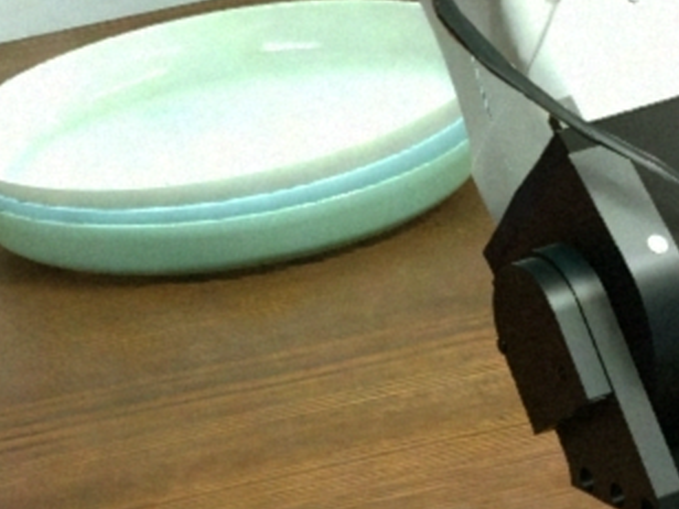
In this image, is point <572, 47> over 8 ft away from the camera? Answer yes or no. no
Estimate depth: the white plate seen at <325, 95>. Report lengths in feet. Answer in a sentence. From where the picture was taken, the white plate seen at <325, 95> is about 5.4 ft away.
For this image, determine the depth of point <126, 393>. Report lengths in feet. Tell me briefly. Point <126, 393> is at a depth of 4.8 ft.
